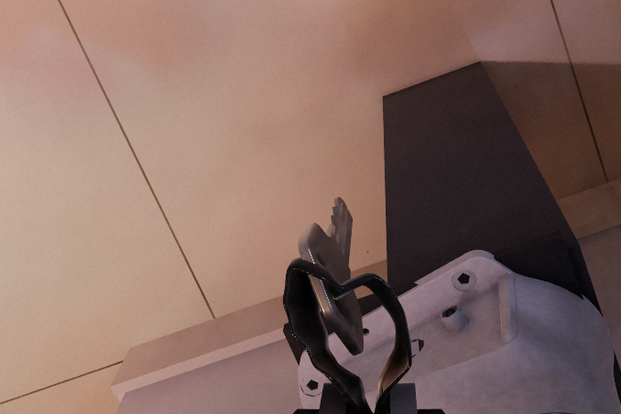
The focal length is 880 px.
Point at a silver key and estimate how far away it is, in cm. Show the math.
Pixel: (310, 282)
Opposite edges: (306, 351), (399, 300)
Apparent span = √((399 - 306)² + (351 - 300)²) = 106 px
Actual span ≈ 2.0 cm
Depth = focal length · actual span / apparent span = 880 · 2.0 / 106 = 16.6 cm
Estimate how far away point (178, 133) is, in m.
1.210
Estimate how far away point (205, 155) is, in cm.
122.1
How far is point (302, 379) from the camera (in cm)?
62.1
